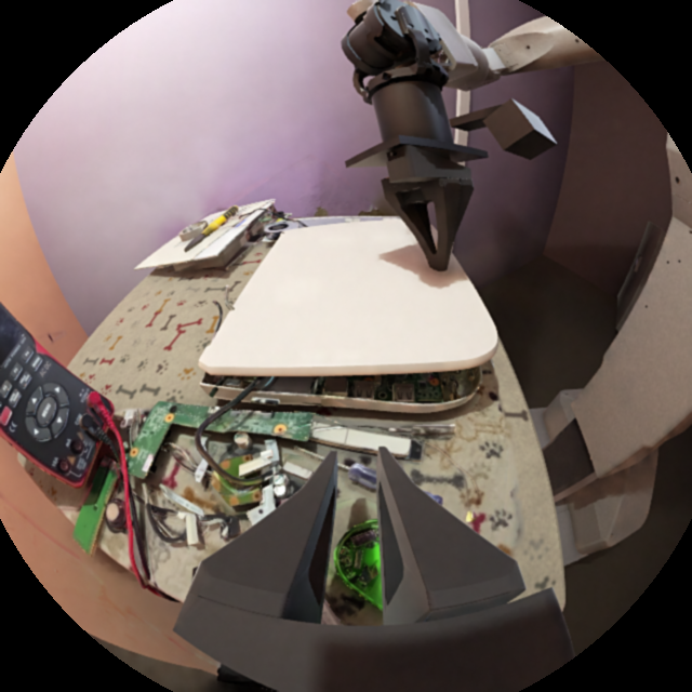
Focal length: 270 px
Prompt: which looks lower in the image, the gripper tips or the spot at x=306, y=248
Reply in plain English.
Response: The gripper tips are lower in the image.

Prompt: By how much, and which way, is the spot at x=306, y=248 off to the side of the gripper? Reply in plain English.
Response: Lining my fingers up with the spot at x=306, y=248 takes a sideways move of 58 millimetres left.

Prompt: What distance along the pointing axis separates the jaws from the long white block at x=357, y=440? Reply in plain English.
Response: In the gripper's forward direction, the gap from the tips to the long white block at x=357, y=440 measures 39 millimetres.

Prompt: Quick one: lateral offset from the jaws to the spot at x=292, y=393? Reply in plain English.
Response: To be in line with the spot at x=292, y=393, the fingertips should slide 41 millimetres left.

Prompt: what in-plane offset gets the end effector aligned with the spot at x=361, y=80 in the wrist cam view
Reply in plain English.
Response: In the wrist camera view, aligning the jaws with the spot at x=361, y=80 takes a move of 3 millimetres right and 251 millimetres up.

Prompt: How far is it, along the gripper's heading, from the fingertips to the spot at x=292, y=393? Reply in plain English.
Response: Only counting the approach direction, the spot at x=292, y=393 is forward of the fingertip plane by 58 millimetres.

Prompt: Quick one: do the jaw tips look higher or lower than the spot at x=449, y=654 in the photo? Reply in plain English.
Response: In the photo, the jaw tips appear higher than the spot at x=449, y=654.

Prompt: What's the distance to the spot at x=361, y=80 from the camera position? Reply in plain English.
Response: The camera is separated from the spot at x=361, y=80 by 154 millimetres.

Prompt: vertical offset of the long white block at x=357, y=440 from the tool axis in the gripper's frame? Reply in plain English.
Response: In the gripper's frame, the vertical correction needed to align with the long white block at x=357, y=440 is 24 millimetres down.

